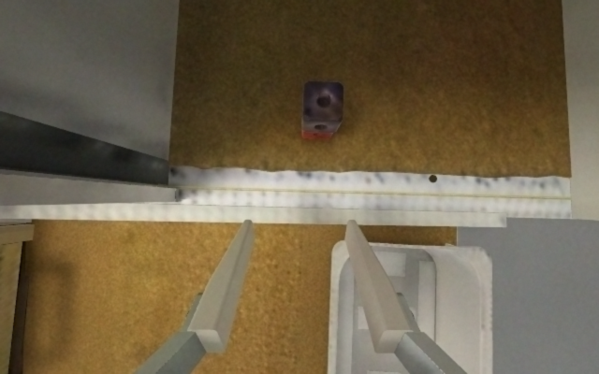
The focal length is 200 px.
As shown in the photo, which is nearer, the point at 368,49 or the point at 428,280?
the point at 368,49

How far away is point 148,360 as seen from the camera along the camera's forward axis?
0.07m

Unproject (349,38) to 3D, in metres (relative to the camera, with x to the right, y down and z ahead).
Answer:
(0.061, -0.180, 0.239)

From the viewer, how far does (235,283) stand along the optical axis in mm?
99

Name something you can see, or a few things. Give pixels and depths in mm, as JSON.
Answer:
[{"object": "purple block", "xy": [324, 101], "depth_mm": 173}]

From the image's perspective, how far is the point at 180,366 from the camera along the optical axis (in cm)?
7.4

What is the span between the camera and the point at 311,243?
0.46 metres

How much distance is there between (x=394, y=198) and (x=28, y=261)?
0.79 metres

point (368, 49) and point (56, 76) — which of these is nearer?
point (56, 76)

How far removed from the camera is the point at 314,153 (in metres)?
0.23

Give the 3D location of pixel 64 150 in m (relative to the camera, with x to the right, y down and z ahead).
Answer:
(-0.149, -0.023, 0.125)

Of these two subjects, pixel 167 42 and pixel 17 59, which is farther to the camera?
pixel 167 42

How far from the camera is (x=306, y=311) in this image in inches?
17.65

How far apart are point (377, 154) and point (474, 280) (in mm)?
339

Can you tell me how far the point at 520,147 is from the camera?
23.5cm

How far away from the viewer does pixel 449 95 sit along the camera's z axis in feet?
0.78

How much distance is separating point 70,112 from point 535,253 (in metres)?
1.11

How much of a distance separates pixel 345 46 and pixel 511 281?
0.91 meters
